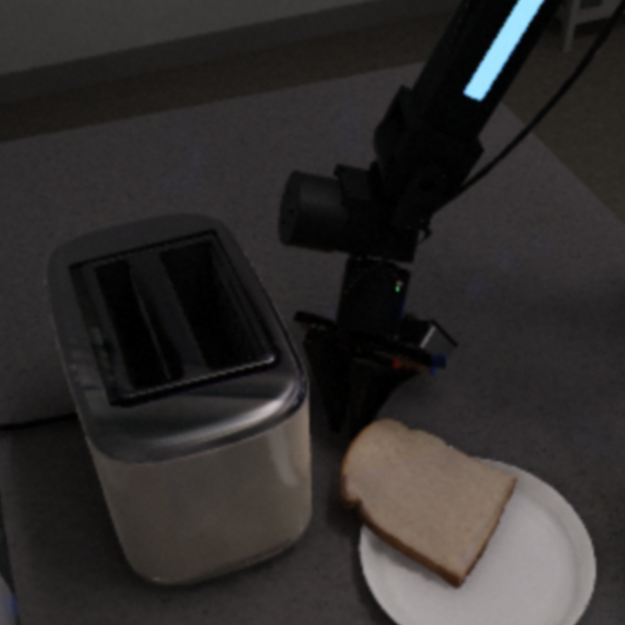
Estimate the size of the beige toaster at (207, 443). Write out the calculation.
Actual size: about 29.8 cm
Edges: (134, 219), (248, 566)
Apparent size = sqrt((248 - 134)^2 + (566 - 219)^2) = 365 px
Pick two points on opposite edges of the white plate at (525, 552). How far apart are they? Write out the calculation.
Actual size: about 18.1 cm
Edges: (392, 620), (577, 517)
Apparent size = sqrt((577 - 392)^2 + (620 - 517)^2) = 212 px
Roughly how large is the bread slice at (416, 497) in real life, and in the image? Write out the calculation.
Actual size: about 13.8 cm
Edges: (342, 459), (492, 536)
Apparent size = sqrt((492 - 342)^2 + (536 - 459)^2) = 169 px
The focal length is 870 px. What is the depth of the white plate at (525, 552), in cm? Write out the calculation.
Distance = focal length * actual size / apparent size = 870 * 18.1 / 212 = 74.3 cm
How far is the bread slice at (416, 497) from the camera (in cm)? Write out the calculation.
Distance = focal length * actual size / apparent size = 870 * 13.8 / 169 = 71.0 cm
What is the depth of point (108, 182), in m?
1.08
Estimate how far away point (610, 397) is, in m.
0.84
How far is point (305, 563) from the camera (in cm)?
71.7
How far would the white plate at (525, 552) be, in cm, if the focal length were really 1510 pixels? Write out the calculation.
Distance = focal length * actual size / apparent size = 1510 * 18.1 / 212 = 128.9 cm
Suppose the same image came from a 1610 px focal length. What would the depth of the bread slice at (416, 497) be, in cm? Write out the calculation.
Distance = focal length * actual size / apparent size = 1610 * 13.8 / 169 = 131.5 cm
